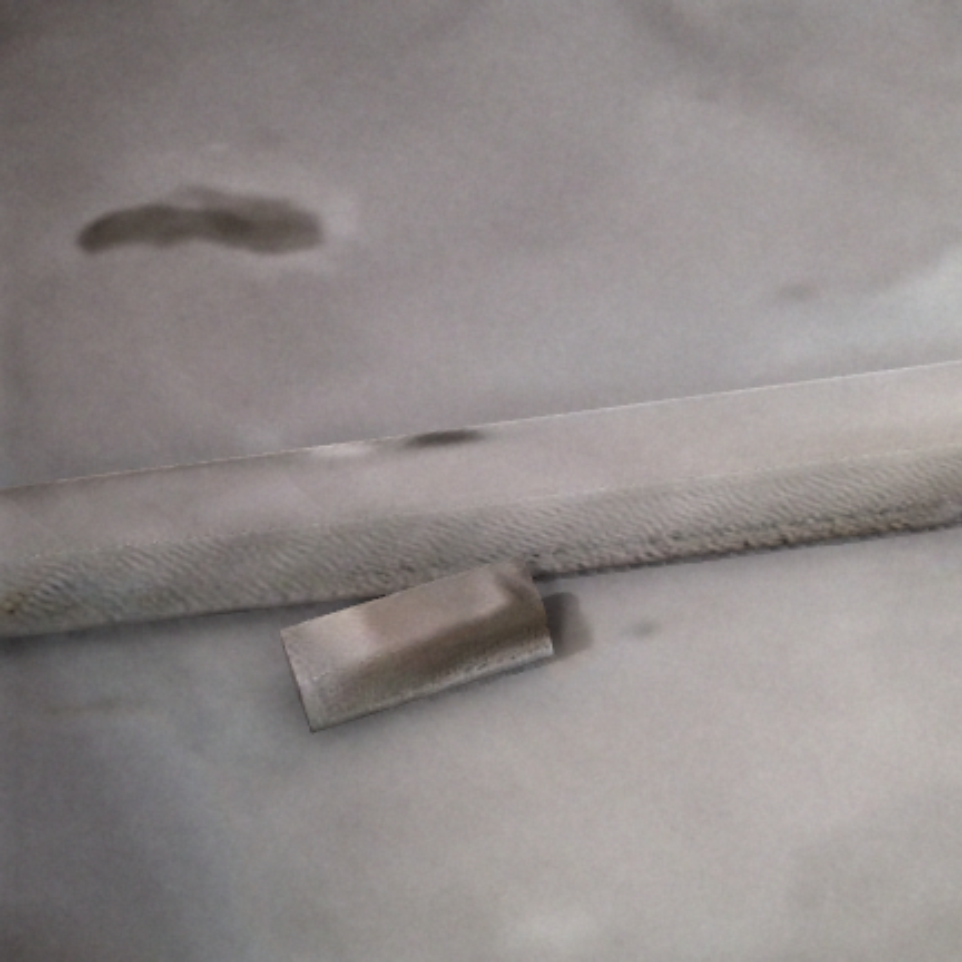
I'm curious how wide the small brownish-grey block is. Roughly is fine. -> 3 centimeters
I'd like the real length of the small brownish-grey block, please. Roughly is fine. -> 7 centimeters
